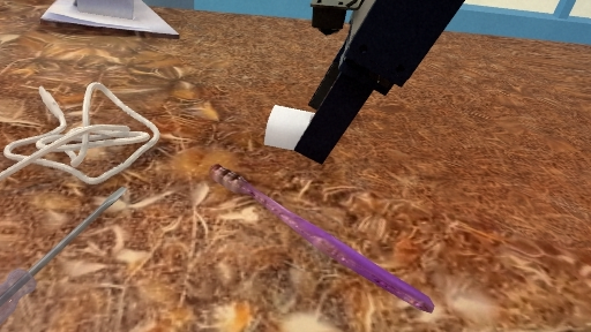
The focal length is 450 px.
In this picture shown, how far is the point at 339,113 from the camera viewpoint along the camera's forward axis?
0.342 meters

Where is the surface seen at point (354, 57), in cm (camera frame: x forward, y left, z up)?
(28.4, -3.7, 6.9)

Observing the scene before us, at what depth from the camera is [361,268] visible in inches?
11.16

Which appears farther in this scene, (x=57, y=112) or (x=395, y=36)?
(x=57, y=112)

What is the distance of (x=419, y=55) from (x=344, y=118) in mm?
83

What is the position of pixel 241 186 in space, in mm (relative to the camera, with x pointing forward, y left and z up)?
(328, 39, -15)

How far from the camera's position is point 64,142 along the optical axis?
0.303 meters

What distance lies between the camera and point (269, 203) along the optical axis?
12.55 inches

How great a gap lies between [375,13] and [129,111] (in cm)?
21.1

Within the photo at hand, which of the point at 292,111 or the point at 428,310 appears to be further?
the point at 292,111

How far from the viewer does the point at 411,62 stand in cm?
28.0

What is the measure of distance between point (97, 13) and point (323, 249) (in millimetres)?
490

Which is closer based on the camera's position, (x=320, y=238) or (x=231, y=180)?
(x=320, y=238)

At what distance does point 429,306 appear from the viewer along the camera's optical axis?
26.7 cm

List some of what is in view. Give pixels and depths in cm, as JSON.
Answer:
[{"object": "purple toothbrush", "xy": [378, 272], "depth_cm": 28.1}, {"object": "clear handled screwdriver", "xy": [14, 287], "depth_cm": 23.2}, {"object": "white cable", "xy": [83, 131], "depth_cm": 30.7}]

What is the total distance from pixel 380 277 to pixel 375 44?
0.144 metres

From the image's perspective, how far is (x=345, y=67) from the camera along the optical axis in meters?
0.300

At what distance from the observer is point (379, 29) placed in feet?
0.893
